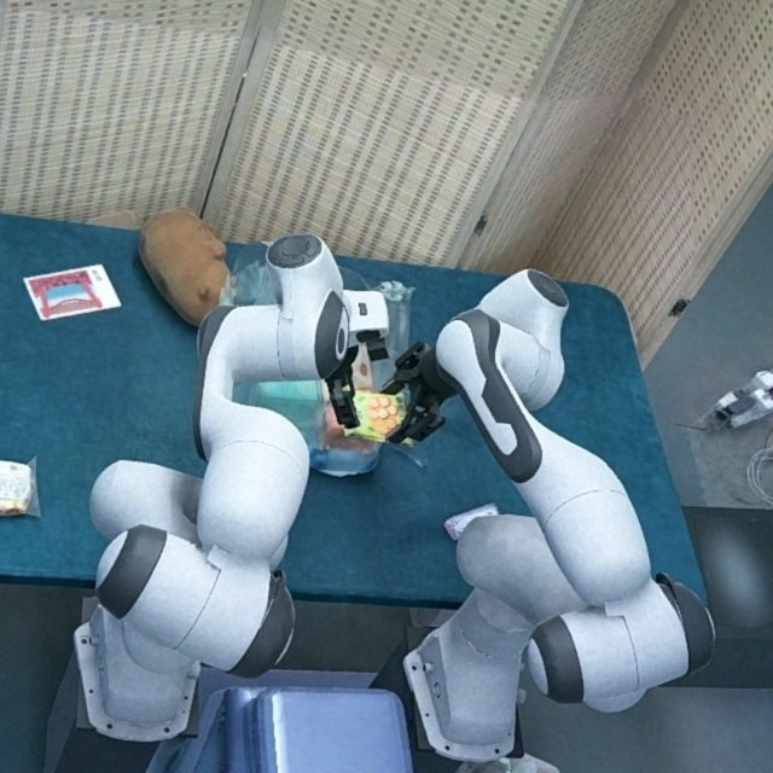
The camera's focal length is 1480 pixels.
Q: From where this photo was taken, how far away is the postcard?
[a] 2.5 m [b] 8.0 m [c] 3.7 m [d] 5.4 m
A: [a]
